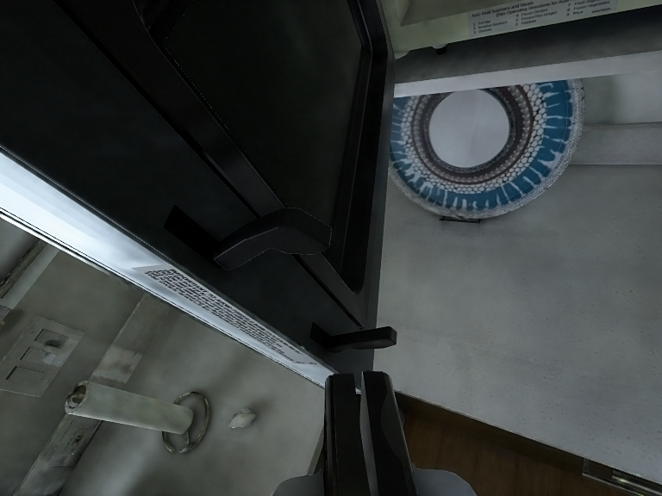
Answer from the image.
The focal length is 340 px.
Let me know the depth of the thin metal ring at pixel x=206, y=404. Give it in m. Around 0.867 m
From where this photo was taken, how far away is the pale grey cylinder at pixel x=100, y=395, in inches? Around 26.2 in
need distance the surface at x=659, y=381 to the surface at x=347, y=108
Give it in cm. Around 69.2 cm
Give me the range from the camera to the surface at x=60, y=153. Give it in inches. Around 2.7 in
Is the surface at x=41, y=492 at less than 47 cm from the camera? No
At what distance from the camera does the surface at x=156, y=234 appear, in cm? Around 8.6 cm
